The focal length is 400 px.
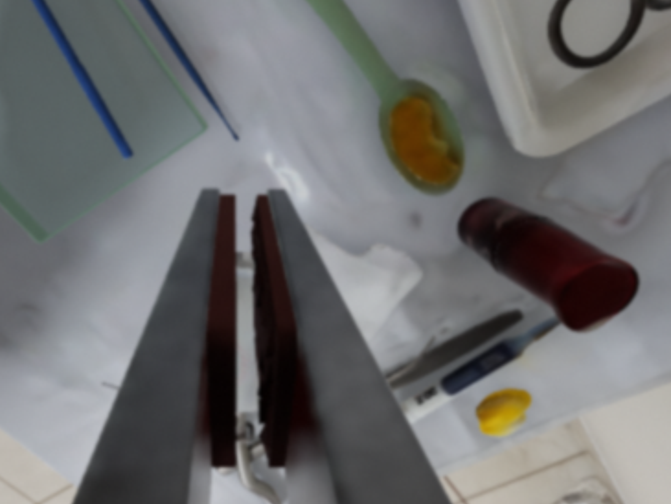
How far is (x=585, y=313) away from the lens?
0.126m

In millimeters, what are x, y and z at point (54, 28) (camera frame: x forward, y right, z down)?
(107, -86, -67)

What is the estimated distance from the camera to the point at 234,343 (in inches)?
1.47

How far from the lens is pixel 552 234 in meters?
0.136

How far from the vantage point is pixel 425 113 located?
0.149 meters

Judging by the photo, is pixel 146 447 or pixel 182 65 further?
pixel 182 65

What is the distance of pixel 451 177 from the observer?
16.1 cm

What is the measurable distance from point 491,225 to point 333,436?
0.137 m

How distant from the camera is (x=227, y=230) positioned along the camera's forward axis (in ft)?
0.189

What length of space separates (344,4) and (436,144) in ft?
0.181

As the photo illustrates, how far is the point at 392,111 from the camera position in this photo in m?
0.146

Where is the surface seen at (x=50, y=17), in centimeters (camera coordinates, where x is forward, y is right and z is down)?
(10.6, -8.6, -7.0)

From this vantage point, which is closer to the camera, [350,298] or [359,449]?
[359,449]

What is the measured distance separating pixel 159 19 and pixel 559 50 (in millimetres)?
129

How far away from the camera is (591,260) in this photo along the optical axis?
0.122m

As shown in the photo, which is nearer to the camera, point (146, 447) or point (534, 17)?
point (146, 447)

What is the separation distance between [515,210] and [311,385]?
138mm
